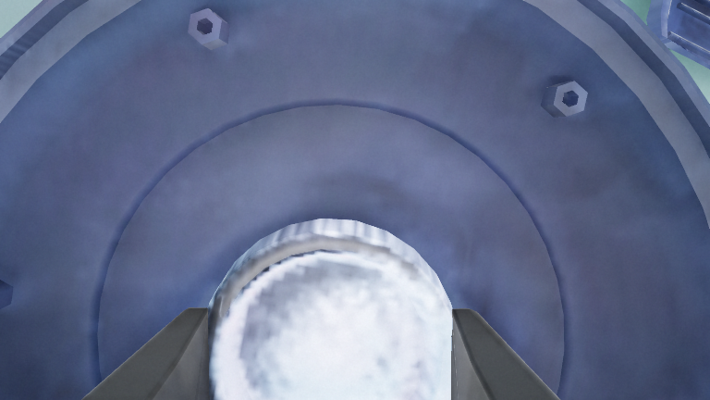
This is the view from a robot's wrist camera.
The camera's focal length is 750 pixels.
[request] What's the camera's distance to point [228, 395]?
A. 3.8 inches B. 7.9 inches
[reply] A. 3.8 inches
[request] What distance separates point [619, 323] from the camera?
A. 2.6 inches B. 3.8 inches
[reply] B. 3.8 inches
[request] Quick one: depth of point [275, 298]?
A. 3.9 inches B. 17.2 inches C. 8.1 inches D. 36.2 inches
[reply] A. 3.9 inches
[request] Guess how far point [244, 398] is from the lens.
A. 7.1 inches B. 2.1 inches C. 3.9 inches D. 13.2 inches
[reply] C. 3.9 inches
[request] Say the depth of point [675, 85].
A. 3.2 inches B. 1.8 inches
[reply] A. 3.2 inches
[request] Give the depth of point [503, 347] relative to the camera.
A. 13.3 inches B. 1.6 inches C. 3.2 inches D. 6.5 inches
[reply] C. 3.2 inches
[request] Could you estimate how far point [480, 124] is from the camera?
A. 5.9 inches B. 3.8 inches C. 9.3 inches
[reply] B. 3.8 inches
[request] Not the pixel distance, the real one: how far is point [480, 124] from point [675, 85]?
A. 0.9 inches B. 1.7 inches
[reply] A. 0.9 inches
